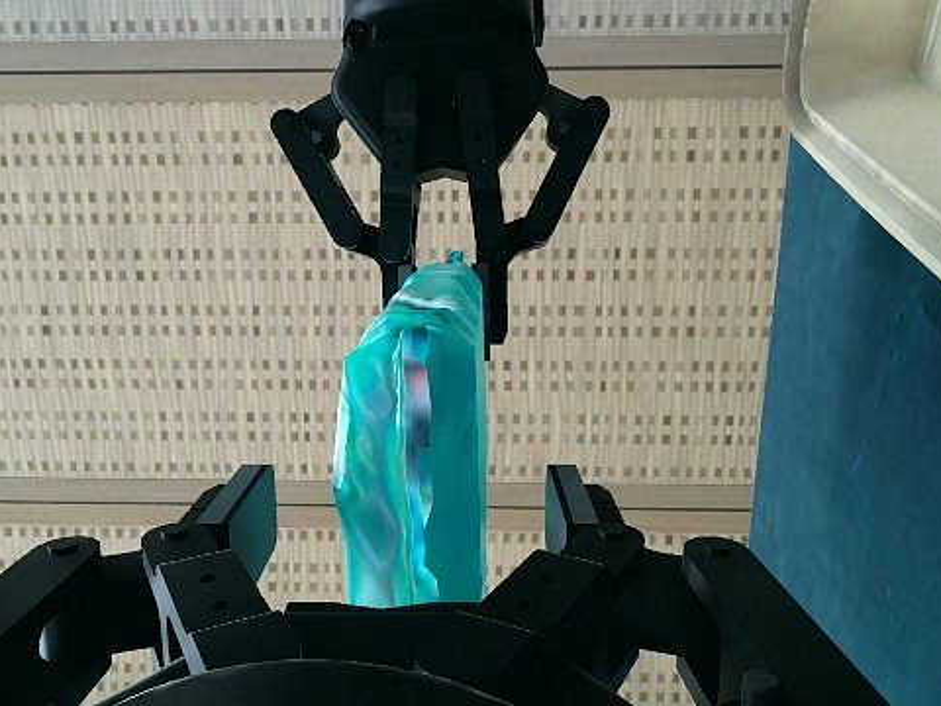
Quick check: fingertips to pixel (373, 67), along the approach axis, how far, in millimetres?
Answer:
141 mm.
Say whether pixel (373, 67) is left of the gripper.
Answer:
Yes.
Is pixel (316, 169) less than 200 mm from where the fingers end?
Answer:
Yes.
tell me up or down in the wrist image to point at pixel (373, 67)
Answer:
Up.
